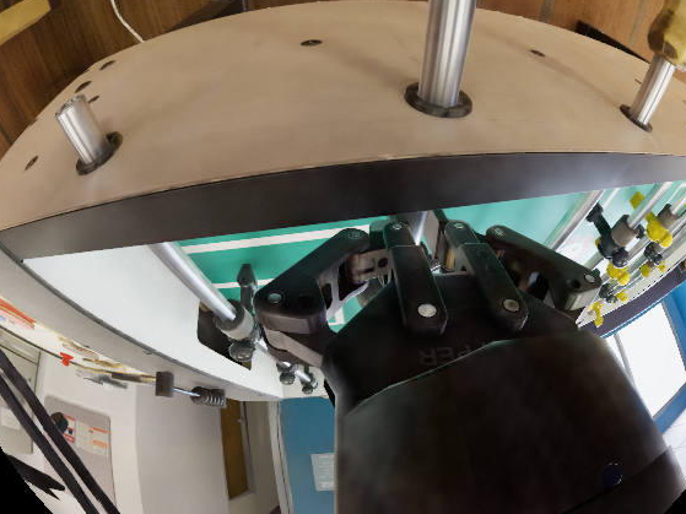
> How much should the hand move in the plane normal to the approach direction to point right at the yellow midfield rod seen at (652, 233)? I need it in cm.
right 43.0 cm; down 7.8 cm
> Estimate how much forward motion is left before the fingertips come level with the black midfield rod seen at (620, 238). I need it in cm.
5.4 cm
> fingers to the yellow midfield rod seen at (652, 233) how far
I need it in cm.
44.6 cm
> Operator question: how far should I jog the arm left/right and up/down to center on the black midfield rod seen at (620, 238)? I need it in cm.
right 28.3 cm; down 6.0 cm
